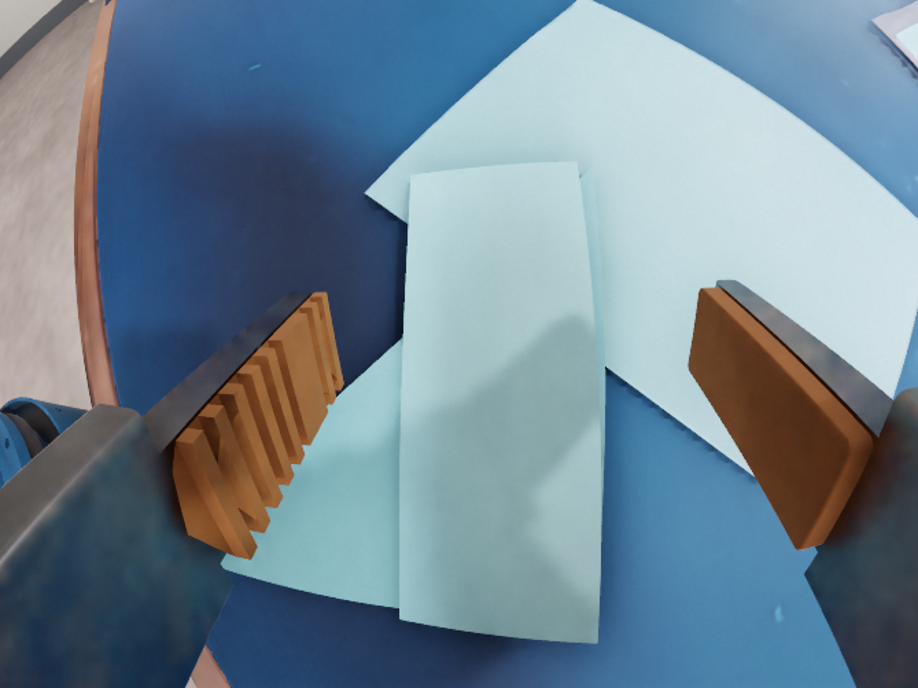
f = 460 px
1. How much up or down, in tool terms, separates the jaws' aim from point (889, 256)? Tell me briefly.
Target offset 5 mm up.
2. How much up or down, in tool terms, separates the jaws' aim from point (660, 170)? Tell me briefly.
Target offset 20 mm up.
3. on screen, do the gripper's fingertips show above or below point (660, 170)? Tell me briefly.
The gripper's fingertips appear below point (660, 170) in the photo.
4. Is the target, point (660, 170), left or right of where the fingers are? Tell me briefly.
Right, that's it.
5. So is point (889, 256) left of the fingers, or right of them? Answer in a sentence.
It's right for point (889, 256).
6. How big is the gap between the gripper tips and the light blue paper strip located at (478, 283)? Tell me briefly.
Something like 31 mm.
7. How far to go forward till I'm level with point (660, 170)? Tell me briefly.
Something like 57 mm.
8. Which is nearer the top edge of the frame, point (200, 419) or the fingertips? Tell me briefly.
The fingertips are nearer the top of the frame than point (200, 419).
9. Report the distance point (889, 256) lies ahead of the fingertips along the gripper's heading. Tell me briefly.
Approximately 42 mm.
